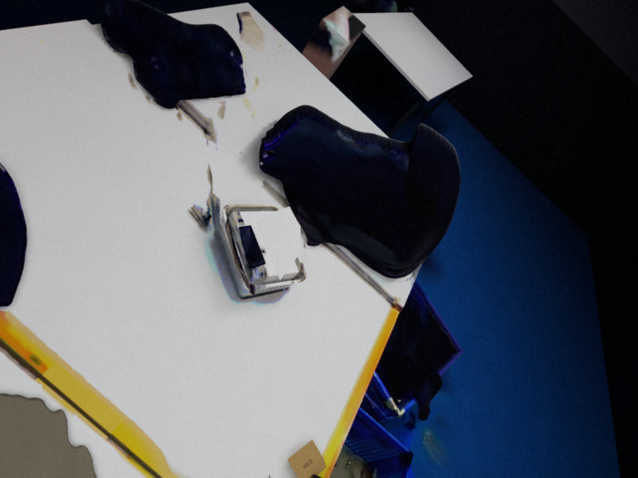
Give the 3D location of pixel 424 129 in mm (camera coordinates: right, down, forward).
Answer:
(570, -590, 2110)

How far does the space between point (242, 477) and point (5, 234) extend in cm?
97.9

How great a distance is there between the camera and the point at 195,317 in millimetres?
1329

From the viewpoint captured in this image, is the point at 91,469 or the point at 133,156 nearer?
the point at 91,469

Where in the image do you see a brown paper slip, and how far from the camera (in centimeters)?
(314, 460), 124.0 centimeters

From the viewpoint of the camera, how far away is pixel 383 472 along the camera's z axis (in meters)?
2.03

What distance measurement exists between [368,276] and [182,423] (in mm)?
1061

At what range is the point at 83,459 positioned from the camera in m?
0.96

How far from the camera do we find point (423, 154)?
2.02 m

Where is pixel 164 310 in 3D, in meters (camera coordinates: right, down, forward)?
(-0.507, 0.236, 1.285)

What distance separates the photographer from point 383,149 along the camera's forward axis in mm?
1991

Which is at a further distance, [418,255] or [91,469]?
[418,255]

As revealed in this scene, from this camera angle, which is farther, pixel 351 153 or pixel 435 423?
pixel 435 423

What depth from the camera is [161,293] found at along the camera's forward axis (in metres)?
1.31

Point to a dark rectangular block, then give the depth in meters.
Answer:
(252, 254), 1.434 meters

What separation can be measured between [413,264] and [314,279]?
62.0 cm

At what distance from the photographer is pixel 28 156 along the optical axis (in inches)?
51.61

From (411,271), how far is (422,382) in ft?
2.19

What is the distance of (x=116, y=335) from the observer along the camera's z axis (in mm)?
1169
